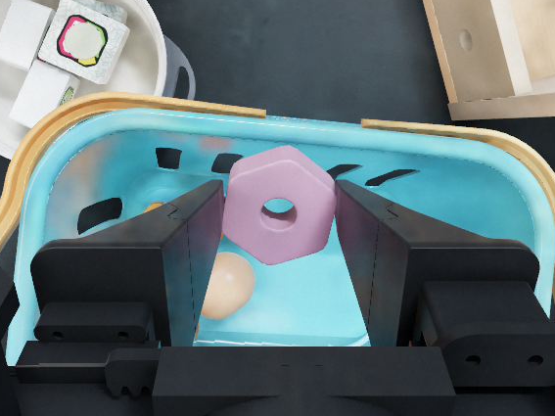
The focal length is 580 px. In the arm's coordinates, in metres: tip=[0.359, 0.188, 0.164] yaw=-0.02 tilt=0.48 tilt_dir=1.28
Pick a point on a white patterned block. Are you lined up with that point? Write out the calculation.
White patterned block: at (84, 35)
Where the gripper would land: (243, 165)
Gap right in the picture ≈ -0.088 m
Gap up in the picture ≈ 0.072 m
Picture right, in the arm's axes = (cos(yaw), sin(yaw)) = (cos(-0.02), sin(-0.02)) = (1.000, -0.020)
Picture up, in the arm's axes = (-sin(yaw), cos(yaw)) = (0.020, 1.000)
Move = gap right × picture right + gap up × picture up = -0.088 × (1.000, -0.020) + 0.072 × (0.020, 1.000) = (-0.087, 0.074) m
Goal = tip + move = (0.359, 0.188) + (-0.087, 0.074) = (0.272, 0.262) m
Distance to move = √((-0.087)² + 0.074²) = 0.114 m
Lined up (within 0.02 m)? 0.114 ≥ 0.02, so no
